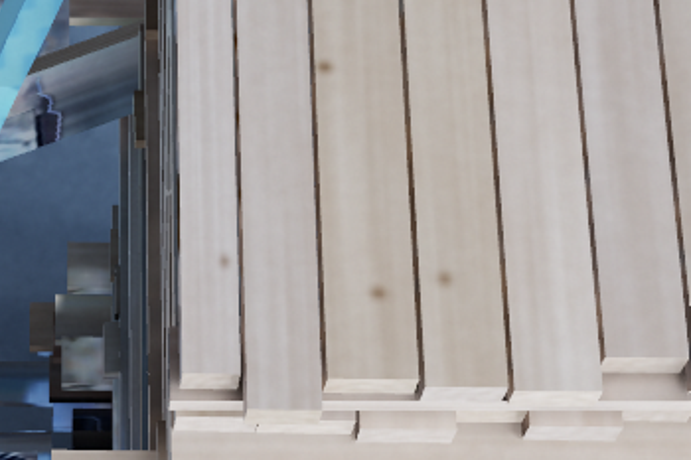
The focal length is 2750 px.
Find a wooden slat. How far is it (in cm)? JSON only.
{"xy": [269, 334], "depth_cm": 188.8}
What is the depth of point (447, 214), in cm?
192.9
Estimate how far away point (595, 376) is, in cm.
187.7
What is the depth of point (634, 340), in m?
1.889
